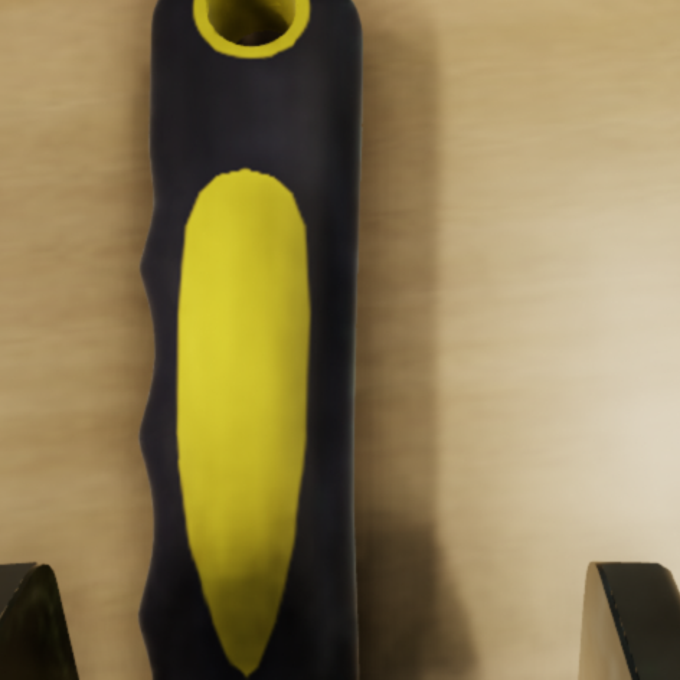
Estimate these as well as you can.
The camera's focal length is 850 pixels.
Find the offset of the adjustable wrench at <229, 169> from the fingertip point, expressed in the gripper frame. 1.3cm to the left, then 3.5cm up, then 3.6cm forward.
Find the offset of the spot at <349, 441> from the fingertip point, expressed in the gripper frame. 0.1cm to the right, then 0.6cm up, then 2.2cm forward.
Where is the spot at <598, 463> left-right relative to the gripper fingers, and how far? 3.4cm to the right.
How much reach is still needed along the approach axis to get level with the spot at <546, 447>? 3.5cm.
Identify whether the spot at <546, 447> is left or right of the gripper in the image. Right.
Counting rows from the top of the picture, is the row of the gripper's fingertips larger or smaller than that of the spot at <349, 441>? Larger.
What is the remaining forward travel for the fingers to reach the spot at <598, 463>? 3.4cm.
